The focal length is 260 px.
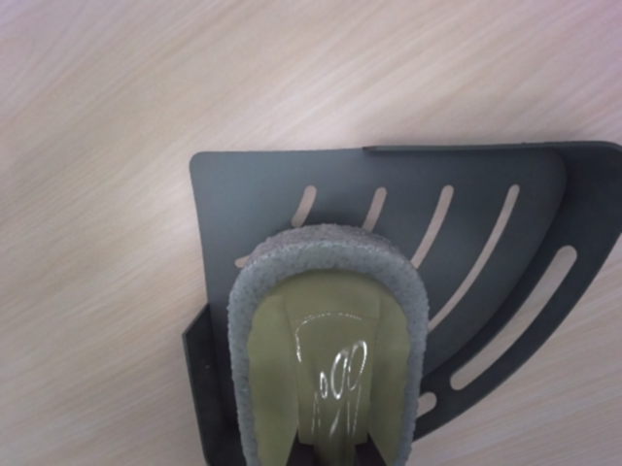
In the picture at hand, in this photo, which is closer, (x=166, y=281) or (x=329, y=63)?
(x=329, y=63)

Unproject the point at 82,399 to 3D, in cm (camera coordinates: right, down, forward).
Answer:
(-18.2, 13.2, 20.7)

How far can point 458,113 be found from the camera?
14.4cm

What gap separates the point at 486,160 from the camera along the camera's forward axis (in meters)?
0.150

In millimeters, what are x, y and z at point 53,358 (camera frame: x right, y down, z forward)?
(-192, 94, 195)

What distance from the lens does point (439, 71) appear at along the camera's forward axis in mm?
138

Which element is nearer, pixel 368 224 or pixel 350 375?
pixel 350 375

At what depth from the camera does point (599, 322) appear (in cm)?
18.4

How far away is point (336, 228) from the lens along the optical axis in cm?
10.4

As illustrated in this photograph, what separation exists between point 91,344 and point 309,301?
205mm

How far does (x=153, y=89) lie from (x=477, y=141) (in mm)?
183

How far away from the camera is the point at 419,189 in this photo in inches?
6.11

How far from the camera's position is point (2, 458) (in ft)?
0.744

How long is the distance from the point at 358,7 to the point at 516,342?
20.8 cm

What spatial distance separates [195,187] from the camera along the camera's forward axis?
155mm

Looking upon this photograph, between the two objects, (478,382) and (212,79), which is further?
(478,382)

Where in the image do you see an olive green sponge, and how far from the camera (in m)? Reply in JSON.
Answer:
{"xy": [324, 377], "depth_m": 0.075}
